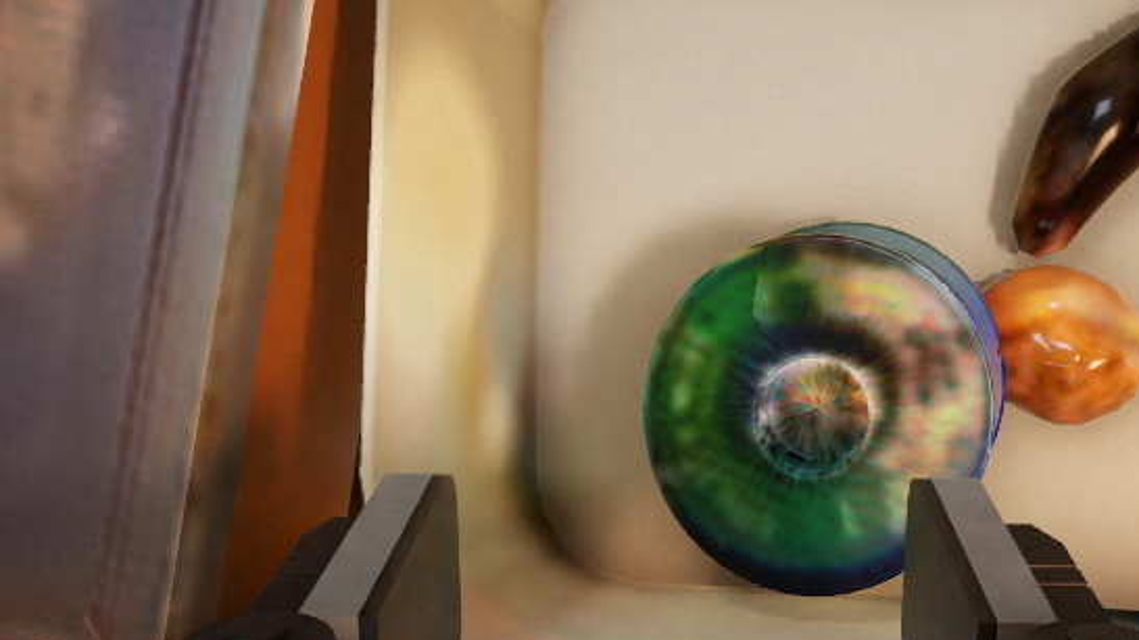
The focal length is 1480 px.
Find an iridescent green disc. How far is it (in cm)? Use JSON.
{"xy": [875, 365], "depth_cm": 20.4}
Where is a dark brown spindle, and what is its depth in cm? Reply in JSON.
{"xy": [1064, 176], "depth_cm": 21.9}
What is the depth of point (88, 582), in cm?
18.9
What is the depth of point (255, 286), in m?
0.197
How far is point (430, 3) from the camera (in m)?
0.212
